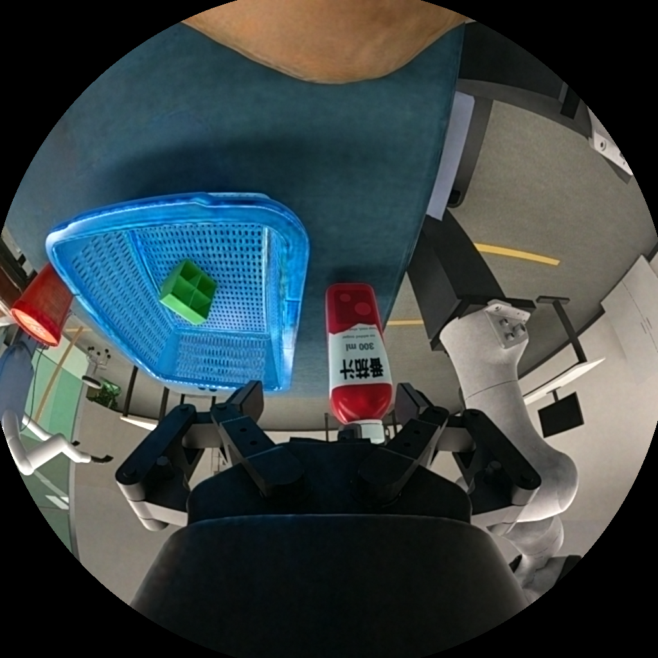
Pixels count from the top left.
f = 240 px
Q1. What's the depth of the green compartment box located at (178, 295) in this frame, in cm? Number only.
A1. 27.1

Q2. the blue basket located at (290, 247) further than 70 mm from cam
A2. Yes

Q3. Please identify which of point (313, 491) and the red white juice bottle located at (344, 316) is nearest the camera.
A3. point (313, 491)

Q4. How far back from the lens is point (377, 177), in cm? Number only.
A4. 19.7

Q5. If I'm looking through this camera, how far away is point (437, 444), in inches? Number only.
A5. 3.7

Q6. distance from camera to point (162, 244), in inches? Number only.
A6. 9.2

